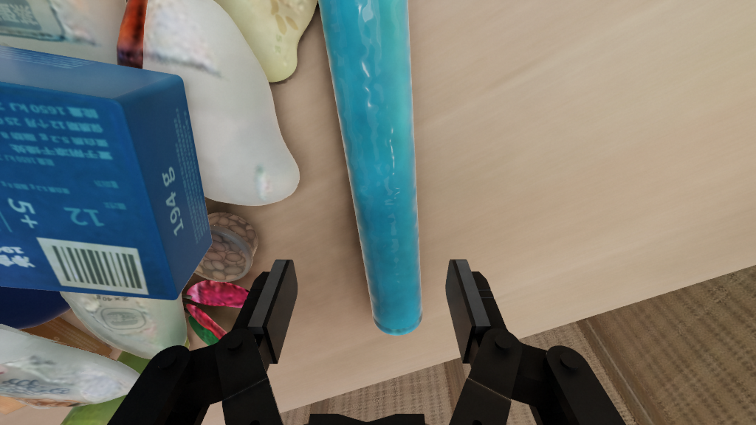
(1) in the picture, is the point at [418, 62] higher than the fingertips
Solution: yes
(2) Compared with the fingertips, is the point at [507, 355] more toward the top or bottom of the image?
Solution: bottom
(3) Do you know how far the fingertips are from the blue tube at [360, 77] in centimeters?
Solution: 9.8
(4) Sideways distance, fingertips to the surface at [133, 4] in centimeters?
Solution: left: 11.3
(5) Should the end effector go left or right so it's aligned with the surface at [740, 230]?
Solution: right
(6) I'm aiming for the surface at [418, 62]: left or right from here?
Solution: right
